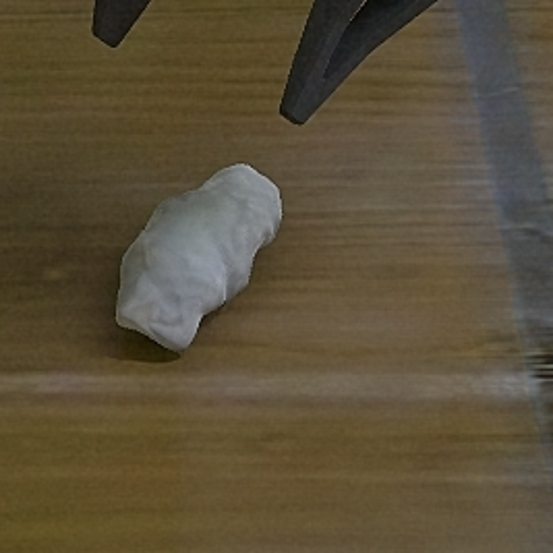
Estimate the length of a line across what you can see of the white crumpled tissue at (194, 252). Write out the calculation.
Real span ~ 3.8 cm
Endpoints: (149, 221), (244, 286)
Span in the image = sqrt((244 - 149)**2 + (286 - 221)**2) = 115 px
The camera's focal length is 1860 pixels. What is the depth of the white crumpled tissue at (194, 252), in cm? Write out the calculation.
Distance from the camera = focal length * real span / span in the image = 1860 * 3.8 / 115 = 61.5 cm
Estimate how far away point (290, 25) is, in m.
0.74
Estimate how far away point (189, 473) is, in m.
0.57
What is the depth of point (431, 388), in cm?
59.1
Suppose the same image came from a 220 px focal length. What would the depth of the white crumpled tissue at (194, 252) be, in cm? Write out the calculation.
Distance from the camera = focal length * real span / span in the image = 220 * 3.8 / 115 = 7.3 cm
